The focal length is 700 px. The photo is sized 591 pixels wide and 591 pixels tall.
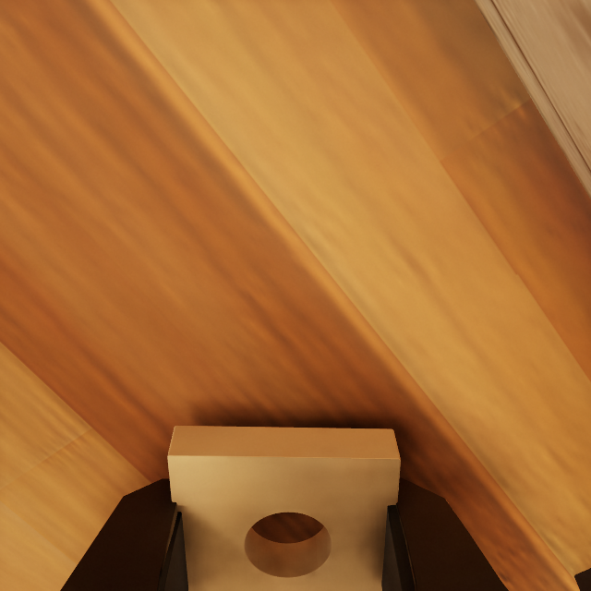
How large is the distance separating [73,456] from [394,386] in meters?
0.071

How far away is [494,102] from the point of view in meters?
0.117

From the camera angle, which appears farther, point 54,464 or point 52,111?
point 54,464

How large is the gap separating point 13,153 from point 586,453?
12.9 centimetres

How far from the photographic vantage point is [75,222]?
12.8 cm

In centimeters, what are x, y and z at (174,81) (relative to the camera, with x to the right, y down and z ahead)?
(-2.0, -3.6, 11.6)

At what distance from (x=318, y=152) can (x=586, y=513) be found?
0.102 m

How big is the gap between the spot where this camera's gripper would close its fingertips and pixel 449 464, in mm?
38

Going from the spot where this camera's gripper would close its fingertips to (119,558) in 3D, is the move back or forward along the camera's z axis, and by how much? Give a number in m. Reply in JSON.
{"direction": "back", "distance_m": 0.024}

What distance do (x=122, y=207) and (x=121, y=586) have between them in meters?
0.064

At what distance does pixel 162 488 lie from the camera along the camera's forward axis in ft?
0.440

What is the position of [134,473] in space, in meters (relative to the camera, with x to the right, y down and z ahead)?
(-0.036, 0.039, 0.153)

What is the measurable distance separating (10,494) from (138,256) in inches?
2.69

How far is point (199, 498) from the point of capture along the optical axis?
13.0 cm

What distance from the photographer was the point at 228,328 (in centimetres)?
13.7

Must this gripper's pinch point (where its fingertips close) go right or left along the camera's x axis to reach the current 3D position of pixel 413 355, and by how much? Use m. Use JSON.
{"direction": "right", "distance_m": 0.025}

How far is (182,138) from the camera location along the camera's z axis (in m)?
0.120

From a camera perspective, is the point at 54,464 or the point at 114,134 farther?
the point at 54,464

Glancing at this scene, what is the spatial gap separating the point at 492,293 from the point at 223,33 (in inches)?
2.65

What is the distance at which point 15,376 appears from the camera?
0.469 feet

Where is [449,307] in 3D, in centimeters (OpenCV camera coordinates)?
(3.0, 0.2, 13.4)

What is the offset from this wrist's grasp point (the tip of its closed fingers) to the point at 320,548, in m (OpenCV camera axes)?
(0.007, 0.005, 0.001)

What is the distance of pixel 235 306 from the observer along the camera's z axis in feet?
0.442

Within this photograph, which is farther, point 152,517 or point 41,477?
point 41,477

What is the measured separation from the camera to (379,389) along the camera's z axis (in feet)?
0.467
